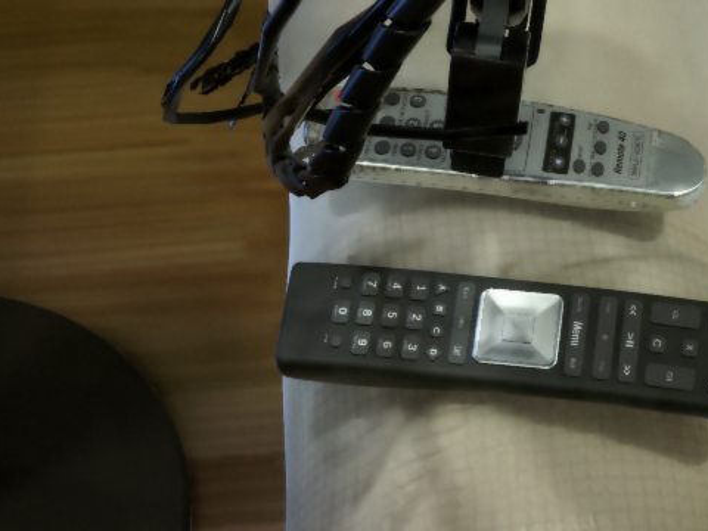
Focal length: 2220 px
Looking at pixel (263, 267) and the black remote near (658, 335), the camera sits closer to the black remote near (658, 335).
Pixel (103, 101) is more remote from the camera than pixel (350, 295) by 0.92m.
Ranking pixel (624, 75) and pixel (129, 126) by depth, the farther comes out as pixel (129, 126).
